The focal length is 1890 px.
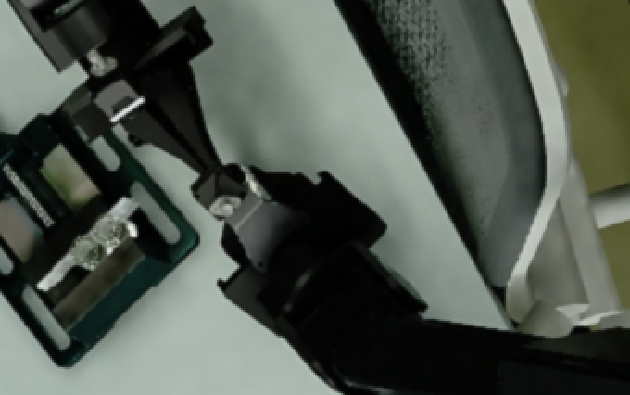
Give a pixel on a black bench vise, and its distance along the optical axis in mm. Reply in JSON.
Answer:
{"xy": [93, 301], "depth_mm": 1271}

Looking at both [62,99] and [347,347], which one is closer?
[347,347]

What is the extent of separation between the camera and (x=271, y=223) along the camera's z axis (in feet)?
3.87

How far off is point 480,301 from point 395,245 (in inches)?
2.72

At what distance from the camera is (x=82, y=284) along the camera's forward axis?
127.6 centimetres

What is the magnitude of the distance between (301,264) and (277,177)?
8.5 cm

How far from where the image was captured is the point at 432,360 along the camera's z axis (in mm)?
1038

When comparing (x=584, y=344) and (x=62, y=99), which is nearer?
(x=584, y=344)

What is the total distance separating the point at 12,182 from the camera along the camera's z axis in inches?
51.89

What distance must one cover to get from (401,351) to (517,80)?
0.17 m

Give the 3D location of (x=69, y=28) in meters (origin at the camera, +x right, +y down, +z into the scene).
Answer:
(-0.155, -0.106, 1.186)

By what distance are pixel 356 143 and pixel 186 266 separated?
0.478ft

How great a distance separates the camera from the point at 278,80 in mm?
1308

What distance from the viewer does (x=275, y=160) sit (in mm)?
1297

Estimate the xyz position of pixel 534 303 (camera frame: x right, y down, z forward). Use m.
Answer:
(0.152, 0.073, 1.325)

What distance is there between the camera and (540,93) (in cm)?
108.4

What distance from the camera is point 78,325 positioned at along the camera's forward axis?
127.7 cm
